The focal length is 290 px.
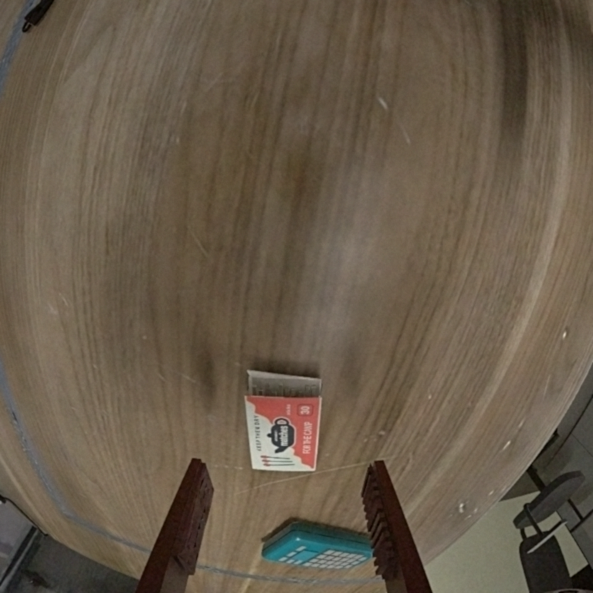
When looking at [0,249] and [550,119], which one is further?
[0,249]

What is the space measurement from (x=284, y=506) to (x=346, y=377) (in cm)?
12.3

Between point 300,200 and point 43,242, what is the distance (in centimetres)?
14.1

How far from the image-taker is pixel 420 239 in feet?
0.383

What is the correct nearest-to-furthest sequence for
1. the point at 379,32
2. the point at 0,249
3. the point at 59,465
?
the point at 379,32 → the point at 0,249 → the point at 59,465

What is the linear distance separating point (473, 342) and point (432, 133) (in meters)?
0.105

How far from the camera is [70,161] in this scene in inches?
4.09

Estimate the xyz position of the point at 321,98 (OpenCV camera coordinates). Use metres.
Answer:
(0.010, -0.081, 0.099)

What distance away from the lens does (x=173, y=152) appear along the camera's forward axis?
10.6 centimetres

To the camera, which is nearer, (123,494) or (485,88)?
(485,88)

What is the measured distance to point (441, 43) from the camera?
87 millimetres

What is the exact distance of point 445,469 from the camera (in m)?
0.163

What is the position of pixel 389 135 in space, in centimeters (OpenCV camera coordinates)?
(3.8, -6.7, 10.4)

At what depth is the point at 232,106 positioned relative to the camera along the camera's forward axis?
0.100 metres

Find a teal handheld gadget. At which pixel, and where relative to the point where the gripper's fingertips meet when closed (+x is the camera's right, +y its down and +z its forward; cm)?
(320, 543), offset (2.2, 11.2, 6.2)

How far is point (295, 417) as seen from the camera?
0.129m

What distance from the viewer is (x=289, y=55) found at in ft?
0.305

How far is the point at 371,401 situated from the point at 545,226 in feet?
0.444
